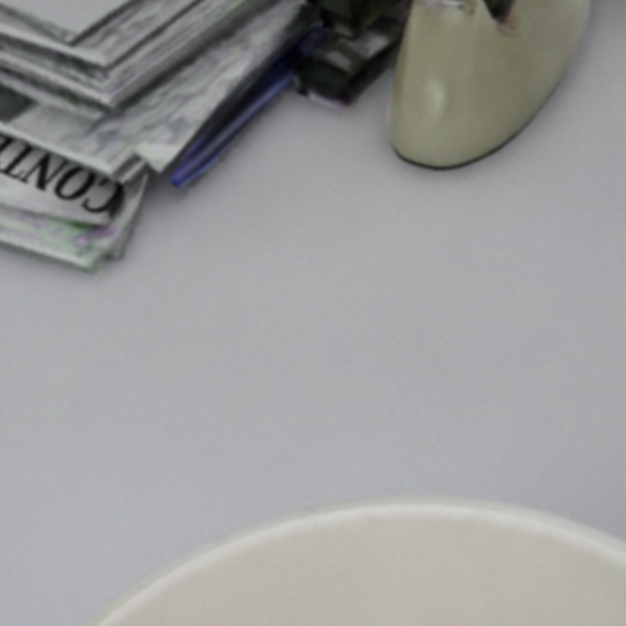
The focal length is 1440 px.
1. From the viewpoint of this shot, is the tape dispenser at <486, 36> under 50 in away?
Yes
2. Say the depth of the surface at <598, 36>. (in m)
0.740 m
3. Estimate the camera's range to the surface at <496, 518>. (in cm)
15.5 cm
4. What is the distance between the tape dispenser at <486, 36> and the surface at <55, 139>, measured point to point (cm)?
19.2 cm
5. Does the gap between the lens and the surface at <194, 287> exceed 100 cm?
No
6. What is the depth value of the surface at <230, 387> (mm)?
558 mm
